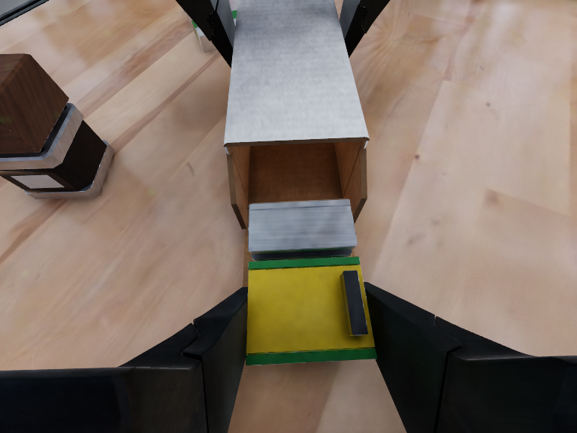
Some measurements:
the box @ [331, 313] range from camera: 3.4 inches
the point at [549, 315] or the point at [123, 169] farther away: the point at [123, 169]
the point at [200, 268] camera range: 5.4 inches
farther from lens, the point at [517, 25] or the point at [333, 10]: the point at [517, 25]
